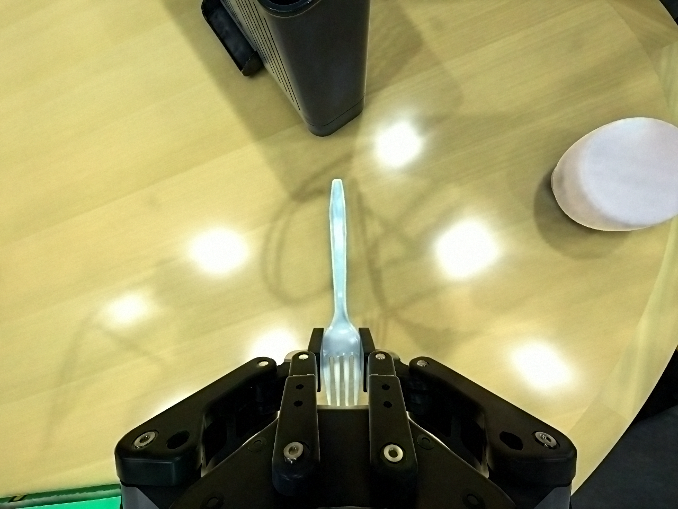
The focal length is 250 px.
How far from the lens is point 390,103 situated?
0.714ft

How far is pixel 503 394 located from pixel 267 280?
8.52 inches

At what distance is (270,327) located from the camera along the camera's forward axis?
21.9 centimetres

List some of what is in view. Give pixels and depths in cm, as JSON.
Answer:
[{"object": "utensil", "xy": [341, 330], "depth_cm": 15.5}]

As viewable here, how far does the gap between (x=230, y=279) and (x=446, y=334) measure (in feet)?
0.637

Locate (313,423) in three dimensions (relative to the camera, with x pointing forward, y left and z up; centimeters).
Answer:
(7.2, 0.7, -5.0)

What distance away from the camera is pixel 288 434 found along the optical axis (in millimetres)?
69

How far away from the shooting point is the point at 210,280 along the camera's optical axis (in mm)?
227

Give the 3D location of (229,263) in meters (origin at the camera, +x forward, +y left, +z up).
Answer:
(0.225, 0.100, -0.008)

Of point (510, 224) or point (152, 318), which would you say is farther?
point (152, 318)

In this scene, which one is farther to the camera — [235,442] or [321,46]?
[321,46]

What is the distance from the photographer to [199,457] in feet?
0.238

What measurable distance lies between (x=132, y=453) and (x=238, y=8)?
24.9 centimetres

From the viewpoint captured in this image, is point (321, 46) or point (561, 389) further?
point (561, 389)

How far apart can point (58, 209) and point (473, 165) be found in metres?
0.396

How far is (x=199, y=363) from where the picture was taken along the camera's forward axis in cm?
22.4

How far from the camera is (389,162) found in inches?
8.47

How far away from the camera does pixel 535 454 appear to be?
0.067 meters
